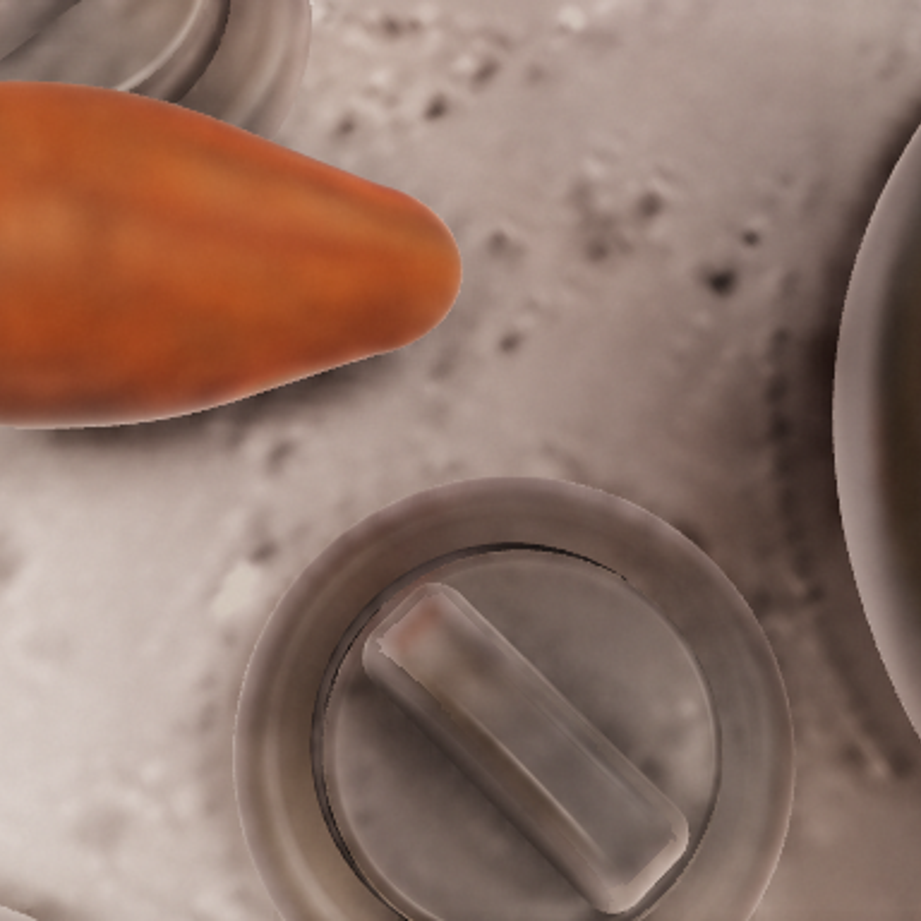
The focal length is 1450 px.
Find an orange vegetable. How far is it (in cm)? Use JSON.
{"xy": [173, 262], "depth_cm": 12.7}
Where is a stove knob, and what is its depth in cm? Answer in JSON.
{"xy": [550, 773], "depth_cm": 11.9}
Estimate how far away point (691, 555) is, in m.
0.14
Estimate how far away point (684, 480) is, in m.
0.15
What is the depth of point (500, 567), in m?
0.14
